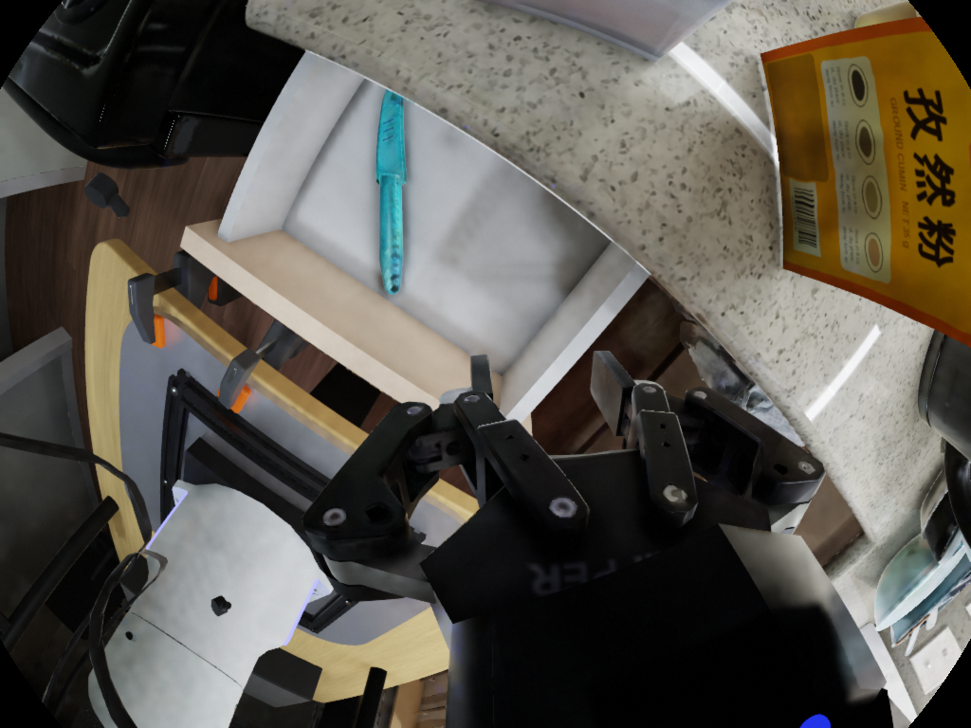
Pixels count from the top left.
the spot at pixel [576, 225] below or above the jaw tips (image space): Above.
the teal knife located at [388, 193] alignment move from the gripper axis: 9.3 cm to the left, 8.1 cm up.
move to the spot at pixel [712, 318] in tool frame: 9.8 cm to the right, 2.1 cm up, 1.5 cm forward.
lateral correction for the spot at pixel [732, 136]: 9.6 cm to the right.
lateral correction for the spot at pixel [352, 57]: 8.8 cm to the left.
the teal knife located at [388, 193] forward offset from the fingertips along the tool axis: 14.9 cm.
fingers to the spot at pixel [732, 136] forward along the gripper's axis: 1.1 cm.
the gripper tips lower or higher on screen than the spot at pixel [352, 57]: Lower.
